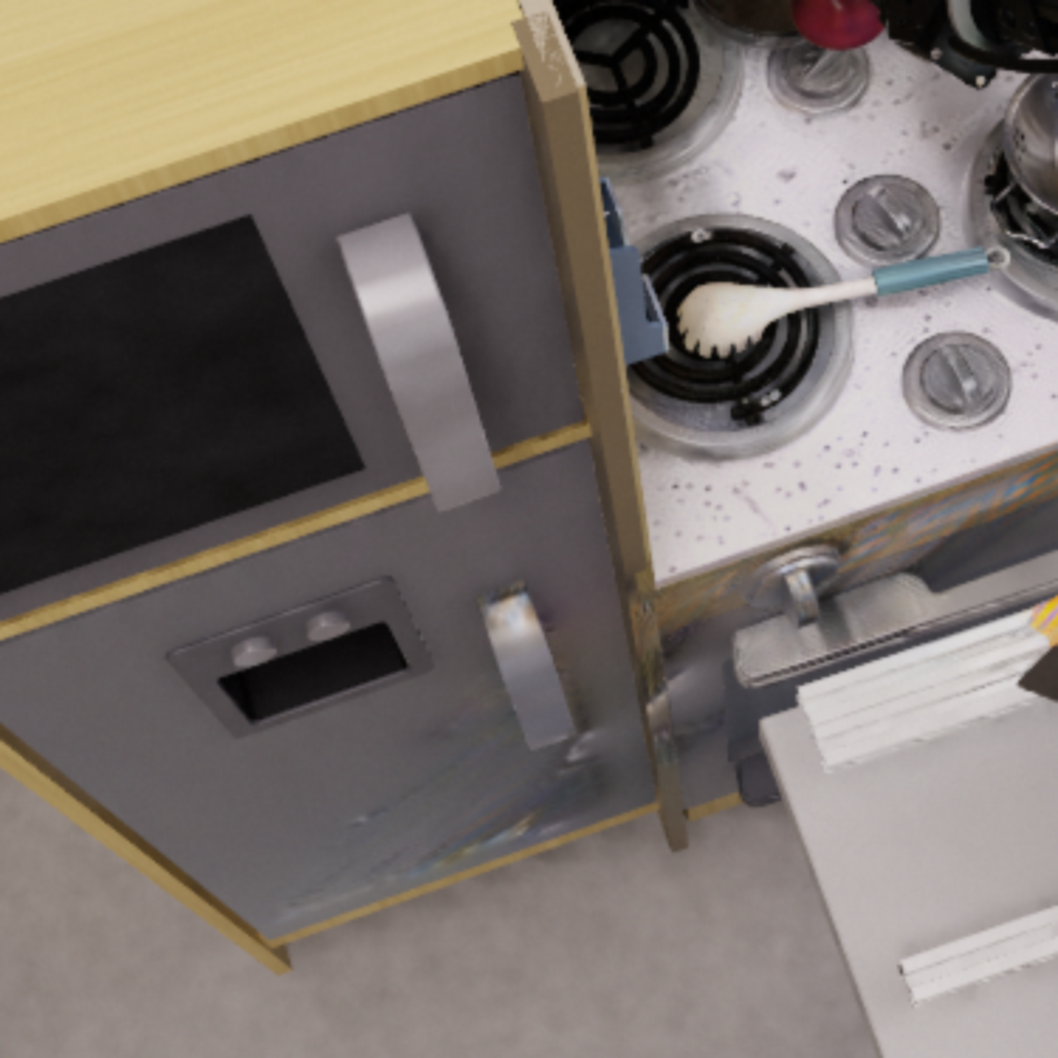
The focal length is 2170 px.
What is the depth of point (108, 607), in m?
0.897
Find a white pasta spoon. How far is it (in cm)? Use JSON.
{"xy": [734, 317], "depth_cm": 105.6}
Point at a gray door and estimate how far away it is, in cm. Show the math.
Location: (235, 712)
Edges: (99, 802), (623, 621)
Apparent size = √((623 - 99)² + (802 - 621)²) = 554 px
True size ≈ 28.6 cm
Distance from the camera = focal length · true size / apparent size = 2170 · 28.6 / 554 = 112.0 cm
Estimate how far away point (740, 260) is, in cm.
108.7
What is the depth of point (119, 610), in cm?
90.2
